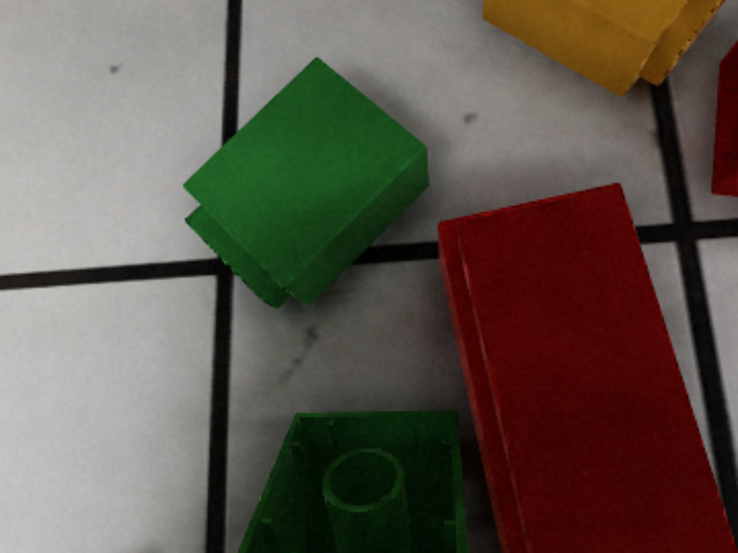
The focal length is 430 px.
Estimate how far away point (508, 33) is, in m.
0.103
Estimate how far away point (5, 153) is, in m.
0.113
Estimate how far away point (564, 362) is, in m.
0.065
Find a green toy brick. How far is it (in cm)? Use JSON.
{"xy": [288, 179], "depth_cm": 8.5}
